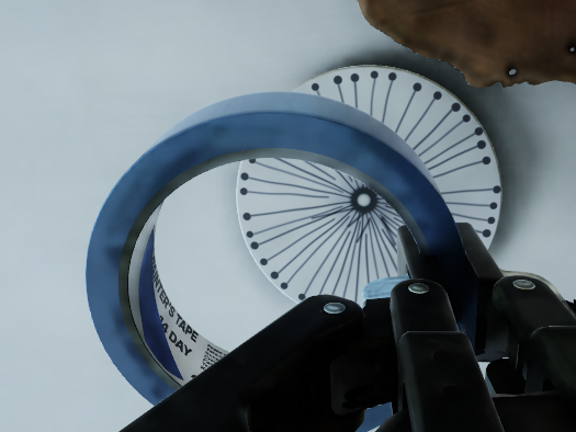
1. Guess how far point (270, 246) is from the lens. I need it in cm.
Maybe 23.9cm.
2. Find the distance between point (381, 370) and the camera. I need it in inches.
Depth: 4.7in.
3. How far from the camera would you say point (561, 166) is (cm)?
Close to 22.5cm.
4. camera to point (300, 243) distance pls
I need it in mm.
Roughly 237mm.
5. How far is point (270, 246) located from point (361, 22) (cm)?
It comes to 9.2cm.
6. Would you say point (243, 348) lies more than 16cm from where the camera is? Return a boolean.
False
